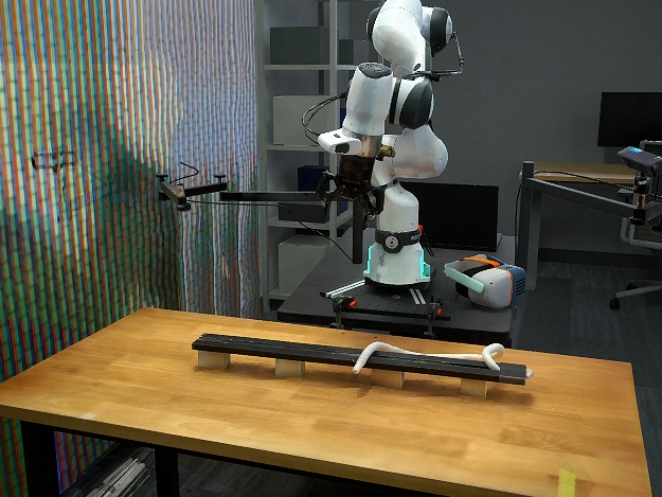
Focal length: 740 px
[request] Work out how far the headset located at (480, 288) is from the camera's viewpoint. Give it in metres. Number only.
[reply] 1.92
[request] Work out how far the spot at (229, 379) is from the camera's viewpoint. Give it in metres. Number only.
[reply] 1.50
[request] Work out how far the spot at (213, 443) is from the camera's viewpoint. Give it in metres. Number only.
[reply] 1.25
[request] Work out how far the spot at (281, 401) is from the camera's viewpoint. Give it in metres. Number only.
[reply] 1.40
[request] Work out how far the spot at (606, 397) is from the camera's viewpoint. Give it in metres. Number only.
[reply] 1.42
[request] Work out how far the spot at (219, 413) is from the camera's viewpoint. Give it in metres. Number only.
[reply] 1.35
